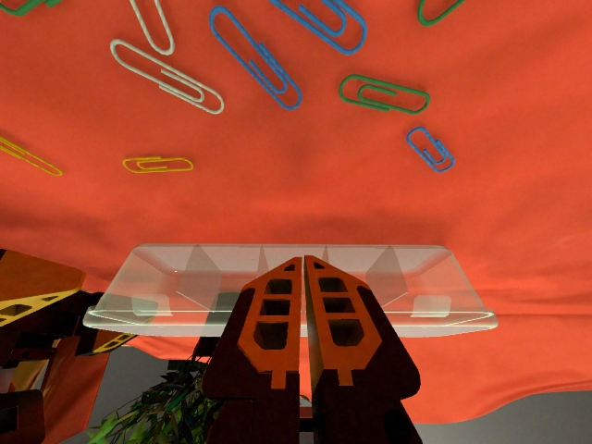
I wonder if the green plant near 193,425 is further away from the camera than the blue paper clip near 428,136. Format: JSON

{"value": true}

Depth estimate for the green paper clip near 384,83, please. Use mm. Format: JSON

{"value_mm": 68}

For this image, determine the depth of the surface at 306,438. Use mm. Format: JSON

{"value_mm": 102}

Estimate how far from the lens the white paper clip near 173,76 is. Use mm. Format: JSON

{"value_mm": 67}

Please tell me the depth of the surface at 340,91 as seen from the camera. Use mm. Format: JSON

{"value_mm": 70}

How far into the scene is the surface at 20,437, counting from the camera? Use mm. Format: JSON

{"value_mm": 139}

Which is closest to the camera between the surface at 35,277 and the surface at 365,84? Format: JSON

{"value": "surface at 365,84"}

